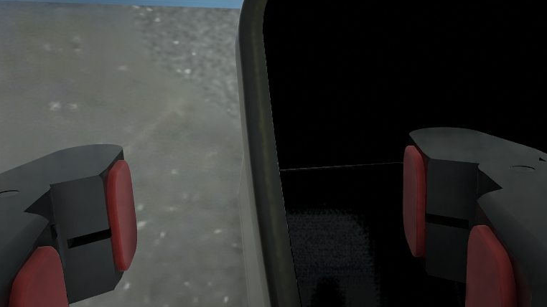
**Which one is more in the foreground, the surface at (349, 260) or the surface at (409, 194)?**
surface at (409, 194)

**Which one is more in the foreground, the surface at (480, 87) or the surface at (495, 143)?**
surface at (495, 143)

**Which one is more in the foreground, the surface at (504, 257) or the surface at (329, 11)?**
surface at (504, 257)

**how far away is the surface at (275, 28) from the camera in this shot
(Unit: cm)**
24.4

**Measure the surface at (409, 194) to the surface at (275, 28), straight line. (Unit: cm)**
11.0

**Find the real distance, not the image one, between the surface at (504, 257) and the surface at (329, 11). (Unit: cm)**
18.6

